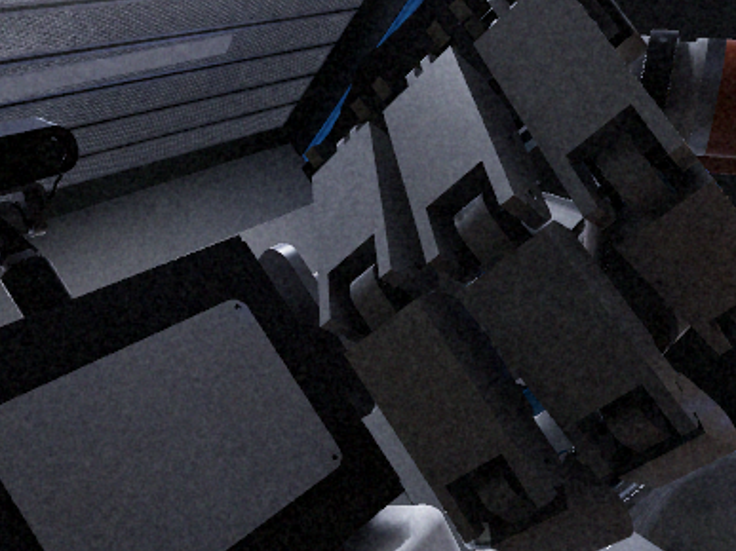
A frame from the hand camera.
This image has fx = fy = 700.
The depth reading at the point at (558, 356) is 15.8cm.
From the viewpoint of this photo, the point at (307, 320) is 67.4cm away.
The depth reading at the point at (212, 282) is 61.7cm.
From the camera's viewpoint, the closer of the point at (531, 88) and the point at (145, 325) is the point at (531, 88).
